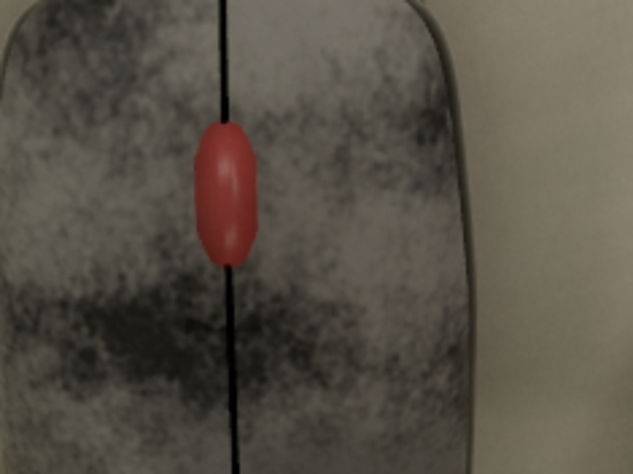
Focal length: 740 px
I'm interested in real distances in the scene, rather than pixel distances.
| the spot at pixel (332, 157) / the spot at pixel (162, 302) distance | 0.022 m |
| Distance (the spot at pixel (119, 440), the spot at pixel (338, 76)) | 0.043 m |
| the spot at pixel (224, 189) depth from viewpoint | 0.070 m |
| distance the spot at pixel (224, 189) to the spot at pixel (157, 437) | 0.026 m |
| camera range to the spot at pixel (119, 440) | 0.074 m |
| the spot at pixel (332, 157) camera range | 0.073 m |
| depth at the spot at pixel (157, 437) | 0.074 m |
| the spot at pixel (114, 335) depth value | 0.073 m |
